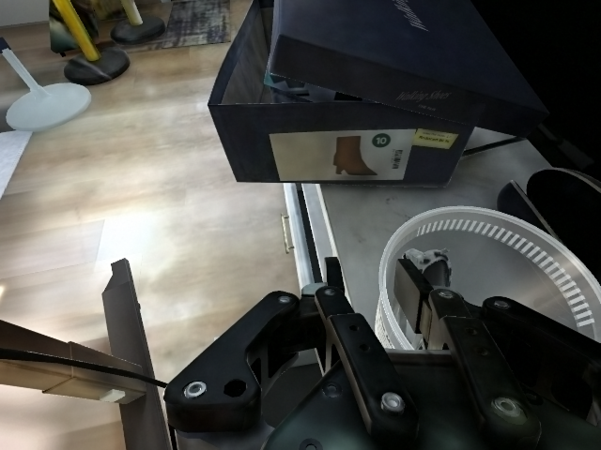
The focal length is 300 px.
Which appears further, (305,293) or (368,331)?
(305,293)

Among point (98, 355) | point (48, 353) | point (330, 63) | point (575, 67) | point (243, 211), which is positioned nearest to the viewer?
point (330, 63)

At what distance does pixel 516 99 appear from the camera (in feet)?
0.949

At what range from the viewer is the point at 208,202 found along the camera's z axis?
1.188m

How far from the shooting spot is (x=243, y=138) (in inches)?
13.35

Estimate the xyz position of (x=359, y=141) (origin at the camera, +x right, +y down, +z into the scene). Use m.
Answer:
(0.063, -0.091, 0.329)

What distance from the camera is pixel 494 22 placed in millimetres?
401

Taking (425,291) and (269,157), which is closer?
(425,291)

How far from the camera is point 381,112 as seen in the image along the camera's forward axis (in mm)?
297

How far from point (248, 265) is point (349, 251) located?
2.393 feet

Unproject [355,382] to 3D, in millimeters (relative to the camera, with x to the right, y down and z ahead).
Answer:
(14, 39, 75)

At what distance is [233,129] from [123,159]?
4.130 feet

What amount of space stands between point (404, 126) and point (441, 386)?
0.908 ft

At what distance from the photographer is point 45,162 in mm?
1363

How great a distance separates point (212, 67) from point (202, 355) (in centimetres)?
199.9

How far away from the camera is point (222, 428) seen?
73 millimetres

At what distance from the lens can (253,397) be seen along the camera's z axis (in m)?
0.074
